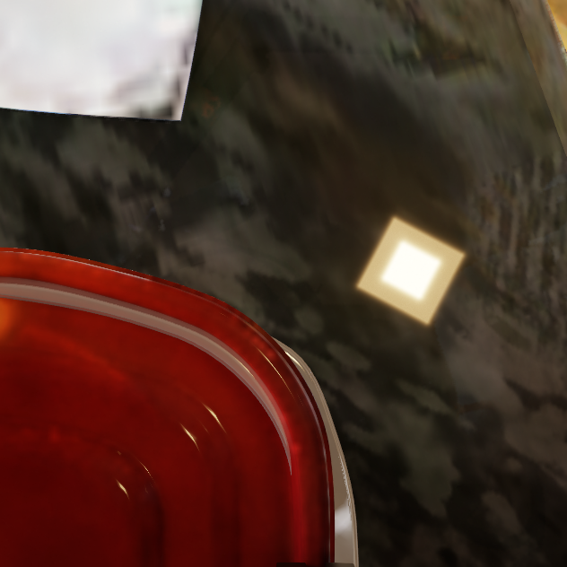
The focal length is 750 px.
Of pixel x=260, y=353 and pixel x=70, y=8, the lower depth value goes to pixel x=260, y=353.
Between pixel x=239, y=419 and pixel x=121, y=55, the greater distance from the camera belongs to pixel x=121, y=55.
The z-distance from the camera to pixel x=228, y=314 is 6.8 in.
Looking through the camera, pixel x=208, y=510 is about 6.8 in away.
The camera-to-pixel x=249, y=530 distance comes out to 6.9 in.
